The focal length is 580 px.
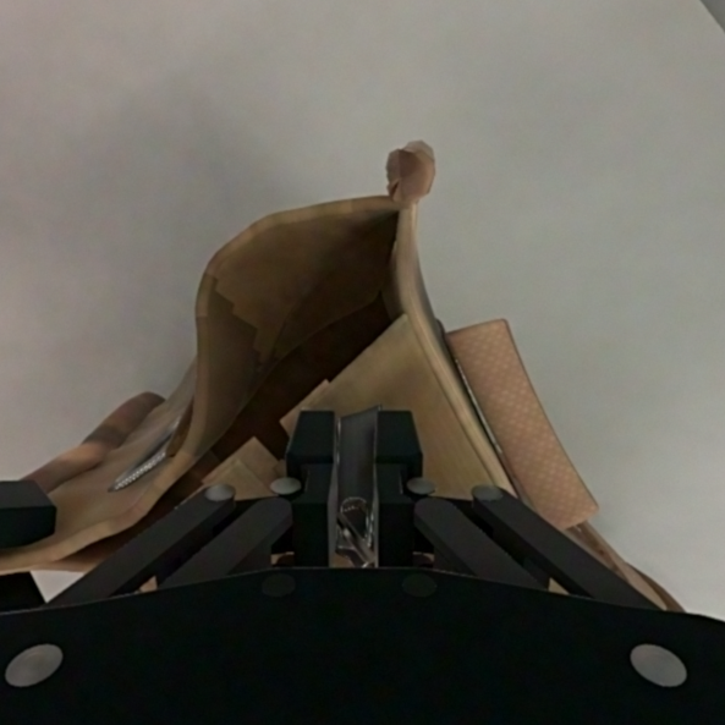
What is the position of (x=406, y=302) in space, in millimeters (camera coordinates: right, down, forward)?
(9, -12, 118)

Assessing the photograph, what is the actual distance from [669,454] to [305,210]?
0.280m

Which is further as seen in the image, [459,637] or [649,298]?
[649,298]

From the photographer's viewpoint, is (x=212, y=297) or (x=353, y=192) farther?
(x=353, y=192)

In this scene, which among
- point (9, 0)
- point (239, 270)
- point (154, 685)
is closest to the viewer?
point (154, 685)

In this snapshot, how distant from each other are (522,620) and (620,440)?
0.285 m

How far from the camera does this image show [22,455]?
12.46 inches

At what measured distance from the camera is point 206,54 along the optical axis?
306mm

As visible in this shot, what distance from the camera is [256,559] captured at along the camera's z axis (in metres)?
0.080

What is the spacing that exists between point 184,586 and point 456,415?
73 mm

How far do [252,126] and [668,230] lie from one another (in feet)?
0.749

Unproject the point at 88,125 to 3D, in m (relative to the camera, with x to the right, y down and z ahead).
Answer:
(-0.144, -0.125, 0.307)

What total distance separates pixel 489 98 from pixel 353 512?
0.264m

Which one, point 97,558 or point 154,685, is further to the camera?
point 97,558

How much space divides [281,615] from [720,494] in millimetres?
332

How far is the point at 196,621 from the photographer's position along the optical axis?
61 millimetres

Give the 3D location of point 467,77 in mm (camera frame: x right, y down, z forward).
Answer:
(55, -150, 307)

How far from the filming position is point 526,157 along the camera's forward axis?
0.309m

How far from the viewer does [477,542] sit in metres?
0.080

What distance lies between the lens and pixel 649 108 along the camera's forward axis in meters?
0.307

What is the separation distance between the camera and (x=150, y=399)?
26.0 centimetres

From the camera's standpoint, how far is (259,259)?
13.3cm

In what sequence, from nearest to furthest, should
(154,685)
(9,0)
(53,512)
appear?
(154,685)
(53,512)
(9,0)
